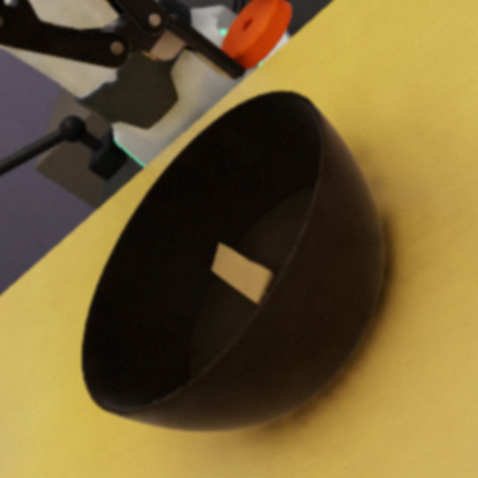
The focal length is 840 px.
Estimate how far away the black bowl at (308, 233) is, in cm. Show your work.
Physical span ≈ 14.2 cm
Edge pixels: (148, 424), (340, 136)
Apparent span = sqrt((340 - 148)^2 + (424 - 136)^2) = 346 px
Depth = focal length * physical span / apparent span = 840 * 14.2 / 346 = 34.5 cm
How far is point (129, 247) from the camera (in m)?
0.462
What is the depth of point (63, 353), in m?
0.609
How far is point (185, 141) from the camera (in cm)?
65.7
